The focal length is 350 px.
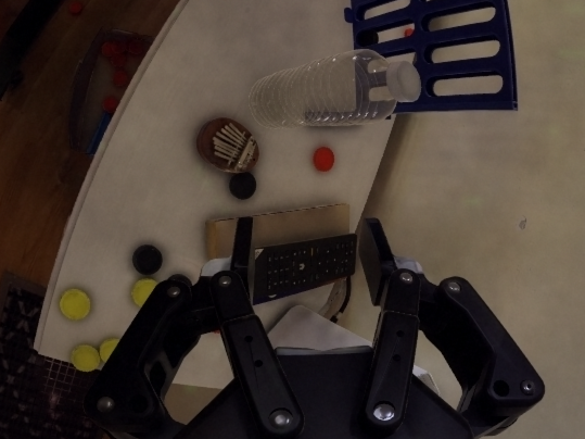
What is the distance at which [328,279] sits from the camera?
1.372 ft

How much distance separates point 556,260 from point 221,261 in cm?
37.4

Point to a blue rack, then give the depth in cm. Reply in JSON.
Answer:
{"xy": [398, 19], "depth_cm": 32.3}

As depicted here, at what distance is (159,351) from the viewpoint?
0.100m

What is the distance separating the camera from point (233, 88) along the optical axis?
0.359 meters

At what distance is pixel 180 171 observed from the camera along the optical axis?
13.50 inches

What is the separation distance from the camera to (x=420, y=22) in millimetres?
305

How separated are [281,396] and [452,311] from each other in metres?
0.069

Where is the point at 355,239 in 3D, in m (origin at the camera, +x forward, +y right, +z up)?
(0.435, 0.080, -0.026)

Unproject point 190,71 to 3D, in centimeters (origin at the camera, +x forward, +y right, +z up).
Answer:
(32.7, -10.6, 15.4)

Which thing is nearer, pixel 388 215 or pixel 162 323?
pixel 162 323

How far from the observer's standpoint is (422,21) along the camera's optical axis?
0.313 metres

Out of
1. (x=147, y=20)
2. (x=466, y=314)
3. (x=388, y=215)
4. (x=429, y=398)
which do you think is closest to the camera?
(x=429, y=398)

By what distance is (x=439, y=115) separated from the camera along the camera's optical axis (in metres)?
0.521

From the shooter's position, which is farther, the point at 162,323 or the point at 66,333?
the point at 66,333

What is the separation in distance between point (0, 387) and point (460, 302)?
3.962 ft

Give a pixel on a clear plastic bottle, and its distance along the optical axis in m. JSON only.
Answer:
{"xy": [303, 87], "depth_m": 0.283}

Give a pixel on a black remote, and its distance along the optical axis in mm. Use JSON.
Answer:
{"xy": [315, 268], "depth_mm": 403}

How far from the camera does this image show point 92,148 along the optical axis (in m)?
0.618

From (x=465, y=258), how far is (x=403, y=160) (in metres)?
0.208
